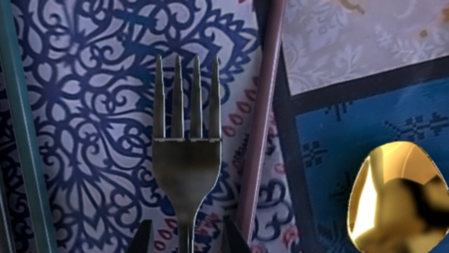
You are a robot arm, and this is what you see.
Moving forward 1cm along where it's aimed, does the hand stay short of the teal chopstick at pixel [18, 117]? Return a boolean.
Answer: true
Should the hand be moved left or right to match up with the pink chopstick at pixel [254, 151]?
Answer: Pretty sure it's right.
Are you pointing at the gold spoon closely enough that the miss is under 3.3cm? Return a boolean.
Answer: false
What's the left-right separation from the fingertips to the metal fork in cm?
Answer: For the metal fork: 0.3cm to the right.
Teleop here — fingers closer to the spot at pixel [24, 96] or the spot at pixel [179, 228]?
Answer: It's the spot at pixel [179, 228].
Should the TCP slide left or right to align with the teal chopstick at pixel [18, 117]?
Answer: Left, that's it.
What is the remaining forward travel for the fingers to reach the pink chopstick at pixel [254, 151] in cm?
Answer: 2.2cm along the approach axis.
What's the forward offset of the metal fork from the fingertips along the tool axis in cm?
Answer: Estimated 2.3cm.
